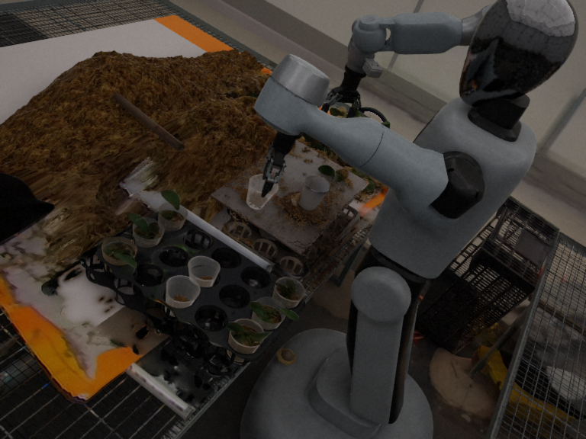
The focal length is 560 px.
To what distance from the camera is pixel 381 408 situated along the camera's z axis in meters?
1.516

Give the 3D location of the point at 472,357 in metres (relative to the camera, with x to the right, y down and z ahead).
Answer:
(0.750, 0.578, 2.329)

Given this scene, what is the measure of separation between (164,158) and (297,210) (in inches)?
15.47

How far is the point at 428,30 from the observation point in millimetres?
1510

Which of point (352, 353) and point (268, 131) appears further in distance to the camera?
point (268, 131)

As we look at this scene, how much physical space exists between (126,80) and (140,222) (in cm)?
49.0

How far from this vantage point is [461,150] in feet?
3.508

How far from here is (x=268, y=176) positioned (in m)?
1.343

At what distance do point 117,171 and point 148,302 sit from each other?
40.6 cm

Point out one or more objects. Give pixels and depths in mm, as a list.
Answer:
- white tube [171, 400]: 1136 mm
- plastic cup [254, 185]: 1462 mm
- potted seedling [262, 307]: 1259 mm
- black plastic crate [453, 298]: 2206 mm
- seedling tray [190, 347]: 1207 mm

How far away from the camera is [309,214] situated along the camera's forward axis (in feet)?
5.162

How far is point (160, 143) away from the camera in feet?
5.005

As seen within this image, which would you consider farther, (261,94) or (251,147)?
(251,147)

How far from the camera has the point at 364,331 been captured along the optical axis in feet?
4.652

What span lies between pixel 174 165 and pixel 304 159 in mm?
462

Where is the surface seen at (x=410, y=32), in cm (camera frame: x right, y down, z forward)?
(32.0, -50.9, 151.7)

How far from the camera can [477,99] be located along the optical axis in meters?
1.096

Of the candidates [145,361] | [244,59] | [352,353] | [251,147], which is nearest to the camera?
[145,361]
